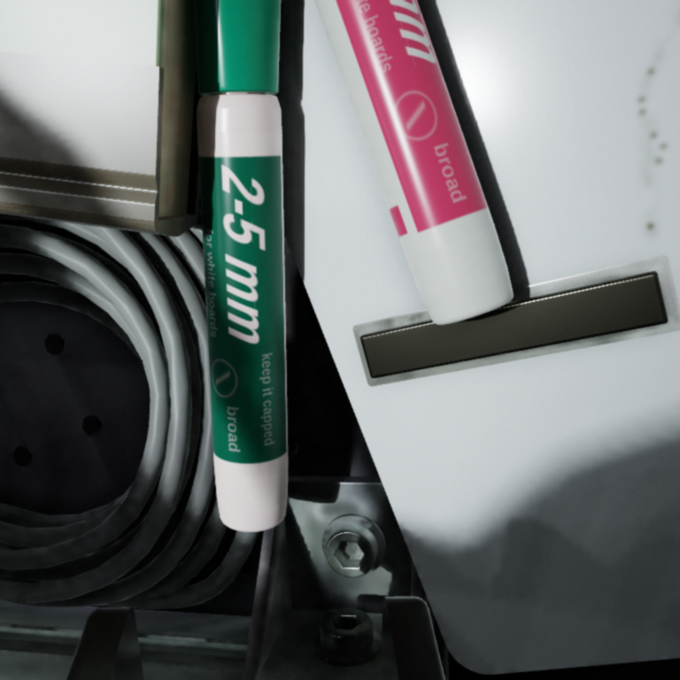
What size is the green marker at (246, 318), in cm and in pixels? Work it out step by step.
Actual size ≈ 9.3 cm
Edges: (238, 92), (255, 532)
Size in the image = √((255 − 238)² + (532 − 92)²) = 440 px
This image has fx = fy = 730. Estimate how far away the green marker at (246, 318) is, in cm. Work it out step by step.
Distance from the camera = focal length × actual size ÷ size in the image = 730 × 9.3 ÷ 440 = 15.4 cm
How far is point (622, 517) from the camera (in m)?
0.142
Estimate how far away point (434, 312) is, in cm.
13.4
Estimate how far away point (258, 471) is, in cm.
15.9
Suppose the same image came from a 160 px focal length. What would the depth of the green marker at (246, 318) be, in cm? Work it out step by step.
Distance from the camera = focal length × actual size ÷ size in the image = 160 × 9.3 ÷ 440 = 3.4 cm
